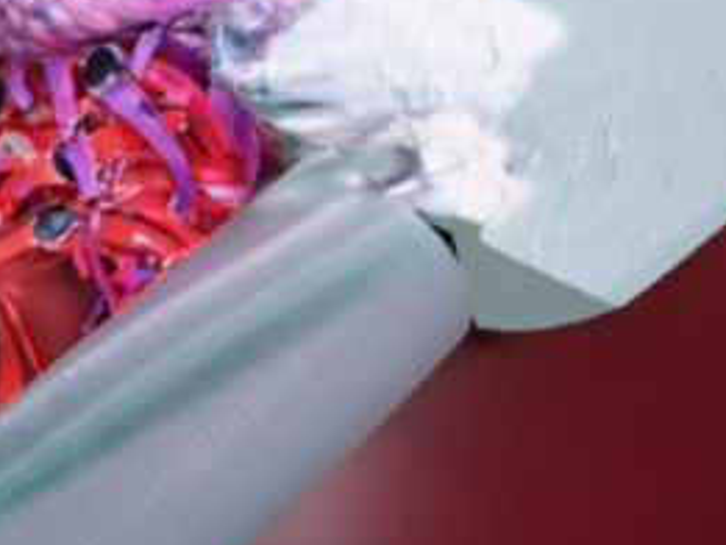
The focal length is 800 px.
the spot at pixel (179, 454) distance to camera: 375 millimeters
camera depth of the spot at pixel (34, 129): 509 millimeters
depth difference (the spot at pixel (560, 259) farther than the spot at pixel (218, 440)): 74 millimeters
